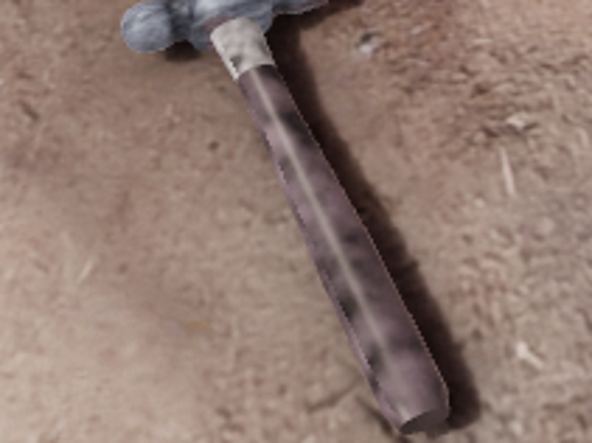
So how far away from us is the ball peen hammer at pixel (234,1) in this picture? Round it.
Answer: 1.02 meters
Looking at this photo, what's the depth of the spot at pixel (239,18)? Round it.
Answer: 1.02 meters
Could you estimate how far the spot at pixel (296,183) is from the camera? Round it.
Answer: 0.97 meters
